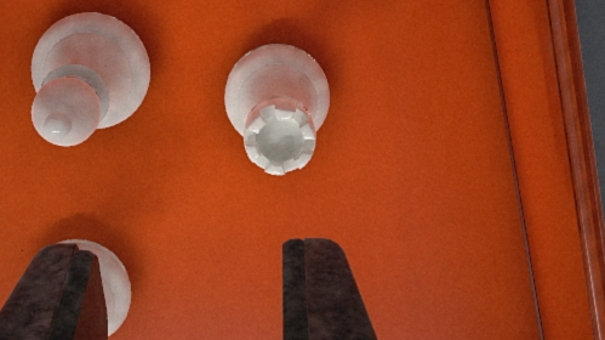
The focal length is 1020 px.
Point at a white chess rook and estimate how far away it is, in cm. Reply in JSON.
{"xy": [277, 114], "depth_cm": 15.1}
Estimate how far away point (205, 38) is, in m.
0.18
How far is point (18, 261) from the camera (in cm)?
19.0
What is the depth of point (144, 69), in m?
0.17
